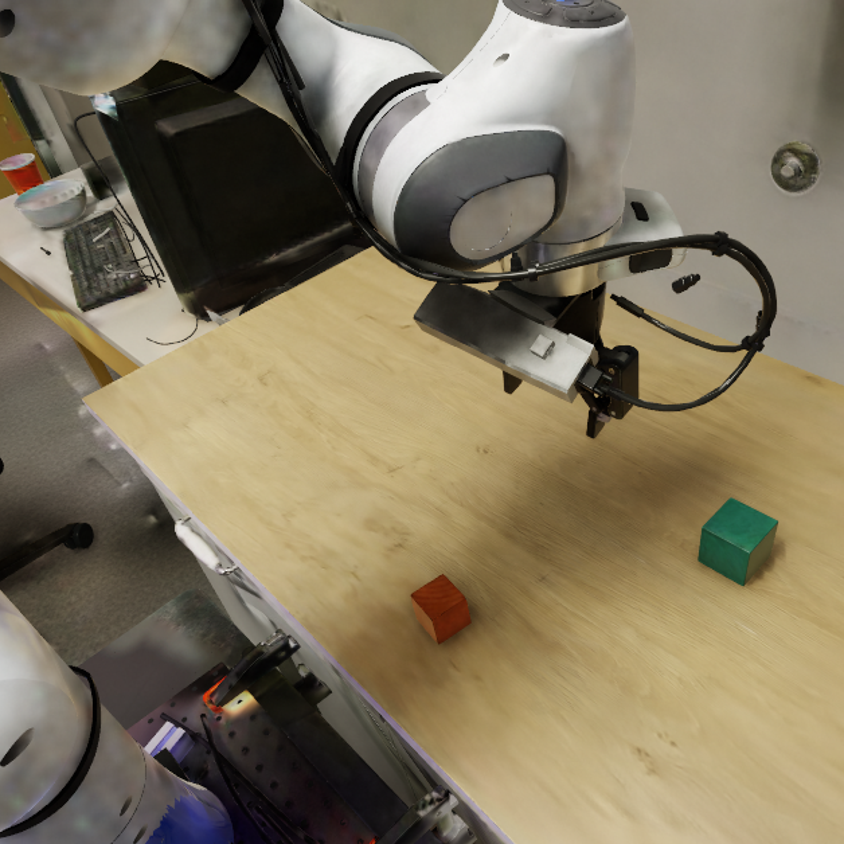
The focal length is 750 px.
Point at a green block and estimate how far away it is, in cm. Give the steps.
Position in the image: (735, 536)
Opposite edges: (718, 572), (753, 509)
Size in pixels = √((753 − 718)² + (572 − 509)²) = 72 px
Real size ≈ 6.8 cm
Depth = focal length × real size / size in pixels = 750 × 6.8 / 72 = 70.8 cm
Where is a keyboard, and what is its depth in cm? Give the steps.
Position in the image: (110, 285)
Opposite edges: (70, 274), (130, 250)
Size in pixels = √((130 − 70)² + (274 − 250)²) = 65 px
Real size ≈ 14.5 cm
Depth = focal length × real size / size in pixels = 750 × 14.5 / 65 = 167.3 cm
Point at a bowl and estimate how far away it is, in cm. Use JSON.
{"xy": [49, 202], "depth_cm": 202.0}
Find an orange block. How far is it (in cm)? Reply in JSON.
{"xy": [445, 598], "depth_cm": 69.3}
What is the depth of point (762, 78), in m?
1.11
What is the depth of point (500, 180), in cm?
41.0
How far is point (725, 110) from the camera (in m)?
1.18
